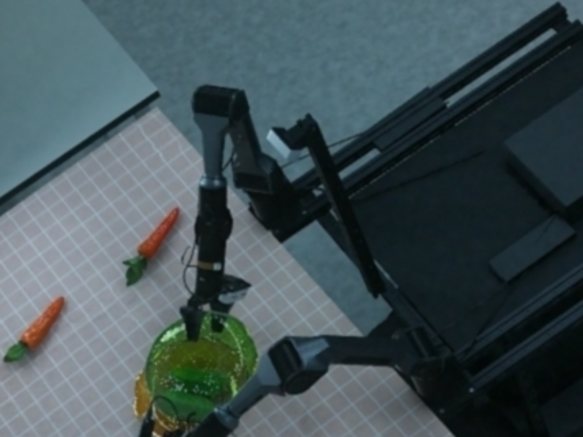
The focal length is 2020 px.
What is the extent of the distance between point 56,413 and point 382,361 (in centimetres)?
77.8

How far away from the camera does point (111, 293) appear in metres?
4.39

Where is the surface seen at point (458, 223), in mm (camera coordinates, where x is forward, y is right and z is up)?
(4304, 355, -12)

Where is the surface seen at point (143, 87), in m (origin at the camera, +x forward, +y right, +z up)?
(4.717, -0.345, 0.306)

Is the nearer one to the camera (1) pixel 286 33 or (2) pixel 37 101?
(2) pixel 37 101

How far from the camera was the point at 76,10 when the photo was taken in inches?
193.70

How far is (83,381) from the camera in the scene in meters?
4.28

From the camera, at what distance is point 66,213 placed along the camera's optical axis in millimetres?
4555

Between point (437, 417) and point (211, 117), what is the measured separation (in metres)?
0.75

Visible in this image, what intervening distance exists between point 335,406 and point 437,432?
0.737 ft

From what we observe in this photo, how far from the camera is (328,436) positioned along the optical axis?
13.264ft

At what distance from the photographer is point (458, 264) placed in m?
4.24

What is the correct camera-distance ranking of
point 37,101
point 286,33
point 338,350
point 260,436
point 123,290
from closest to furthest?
point 338,350 → point 260,436 → point 123,290 → point 37,101 → point 286,33

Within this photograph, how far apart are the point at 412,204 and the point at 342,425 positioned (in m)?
0.57

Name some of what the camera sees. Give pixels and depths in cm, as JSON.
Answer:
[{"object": "orange carrot", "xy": [143, 251], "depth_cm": 439.0}, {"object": "black box", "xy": [563, 155], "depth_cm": 424.8}]

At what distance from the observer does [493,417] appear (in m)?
4.62

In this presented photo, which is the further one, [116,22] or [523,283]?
[116,22]

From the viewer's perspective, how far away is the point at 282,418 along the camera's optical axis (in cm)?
409.4
